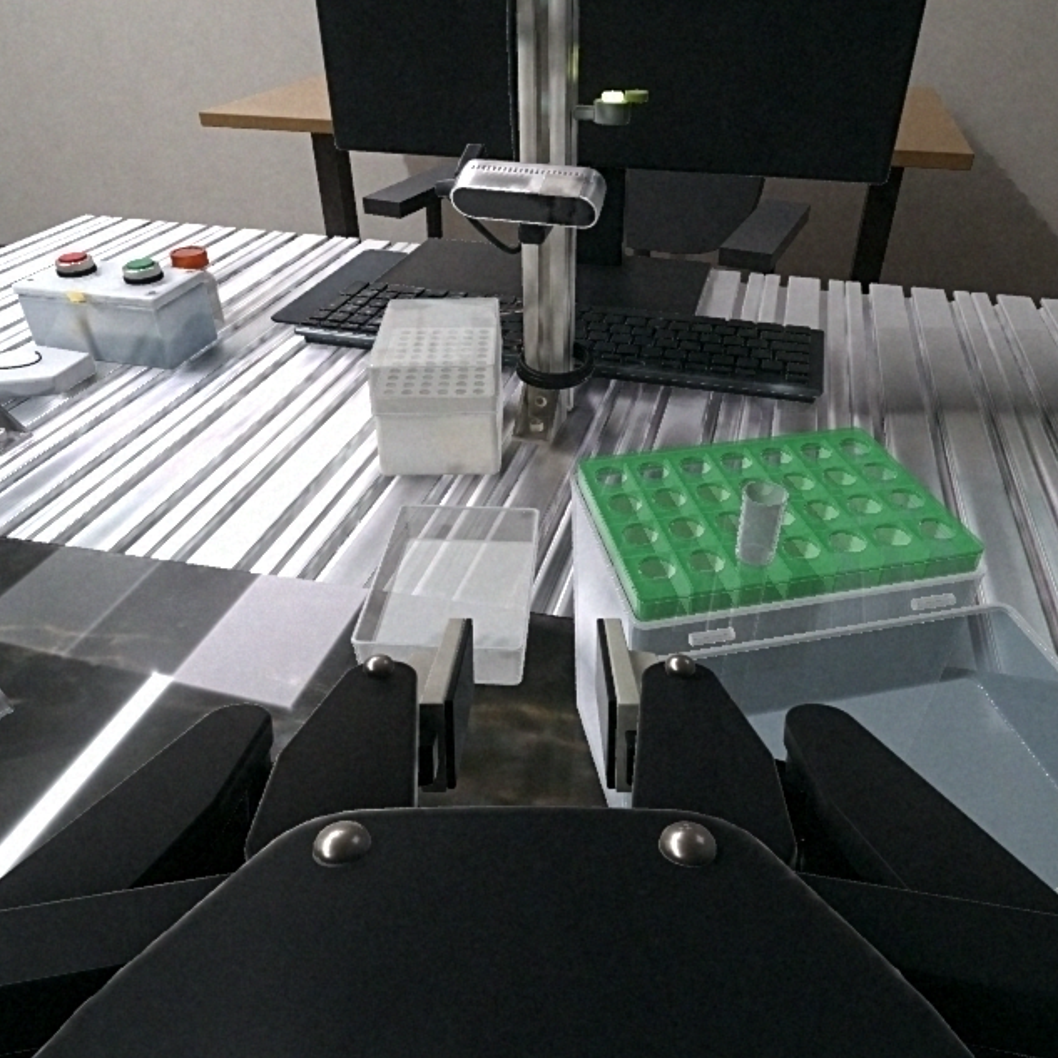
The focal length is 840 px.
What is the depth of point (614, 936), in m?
0.067
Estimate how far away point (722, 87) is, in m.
0.737
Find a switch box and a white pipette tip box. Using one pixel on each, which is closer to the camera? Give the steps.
Switch box: at (119, 320), depth ≈ 67.8 cm
White pipette tip box: at (440, 358), depth ≈ 52.6 cm
Compare the depths: 52.6 < 67.8
Closer to the camera: white pipette tip box
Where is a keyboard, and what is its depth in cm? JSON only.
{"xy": [746, 346], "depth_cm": 68.9}
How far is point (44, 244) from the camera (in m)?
0.970
